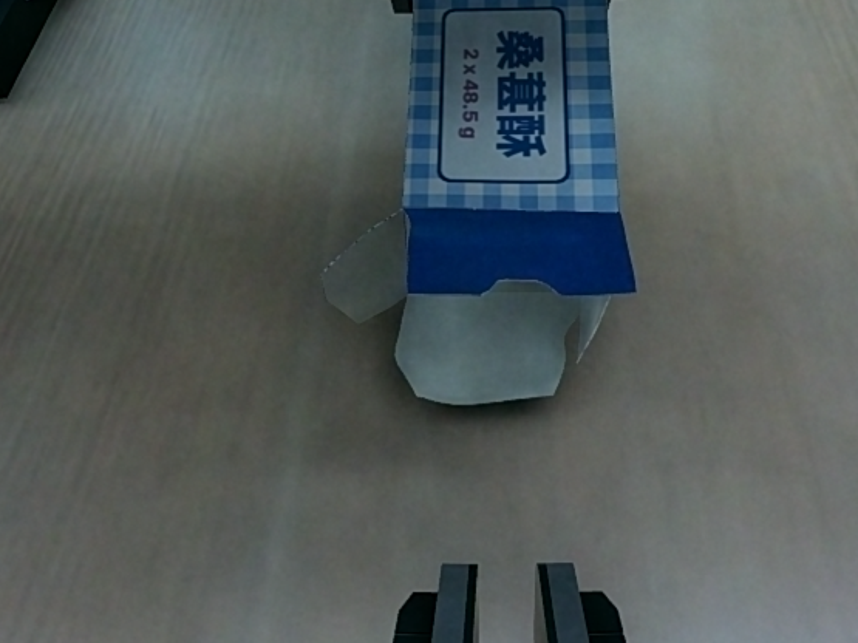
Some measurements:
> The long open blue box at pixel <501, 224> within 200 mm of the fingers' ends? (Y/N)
Y
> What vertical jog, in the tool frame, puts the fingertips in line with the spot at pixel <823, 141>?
Up: 59 mm
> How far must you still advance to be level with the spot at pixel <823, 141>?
Around 199 mm
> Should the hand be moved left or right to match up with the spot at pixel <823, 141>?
Right
